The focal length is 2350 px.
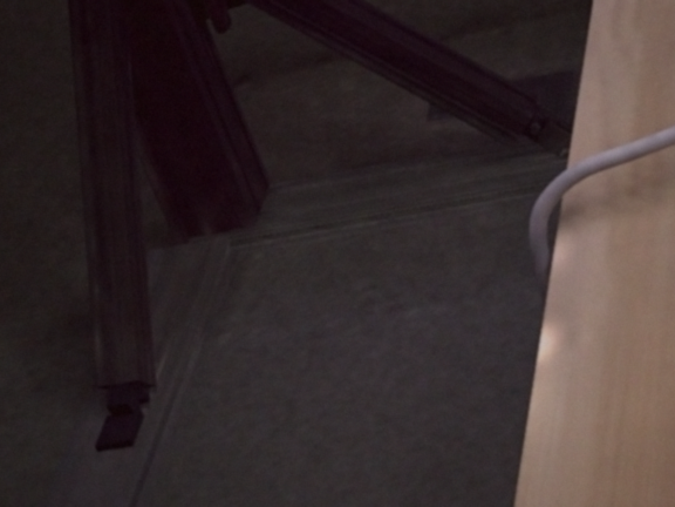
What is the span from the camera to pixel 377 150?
7.291ft

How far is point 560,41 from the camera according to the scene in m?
2.293

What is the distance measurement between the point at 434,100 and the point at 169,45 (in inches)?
9.22

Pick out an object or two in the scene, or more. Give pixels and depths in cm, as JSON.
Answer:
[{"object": "white power cord", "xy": [541, 245], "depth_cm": 78.9}]

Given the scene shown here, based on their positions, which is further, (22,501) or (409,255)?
(409,255)

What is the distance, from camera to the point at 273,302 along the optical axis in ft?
6.720

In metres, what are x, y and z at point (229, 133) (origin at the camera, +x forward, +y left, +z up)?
(2.109, 0.097, 0.108)

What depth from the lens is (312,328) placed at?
6.536 ft

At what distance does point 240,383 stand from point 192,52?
1.009 feet

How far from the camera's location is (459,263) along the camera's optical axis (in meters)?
2.005

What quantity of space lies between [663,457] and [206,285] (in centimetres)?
141.9

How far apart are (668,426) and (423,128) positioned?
1.565 m

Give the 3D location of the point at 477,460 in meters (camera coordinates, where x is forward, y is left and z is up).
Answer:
(1.760, -0.105, -0.155)

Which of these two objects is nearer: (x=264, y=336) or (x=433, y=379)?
(x=433, y=379)

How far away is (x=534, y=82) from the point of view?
2.237 m

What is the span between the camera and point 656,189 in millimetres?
787

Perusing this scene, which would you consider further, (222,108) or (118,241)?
(222,108)

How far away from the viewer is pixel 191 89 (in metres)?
2.055
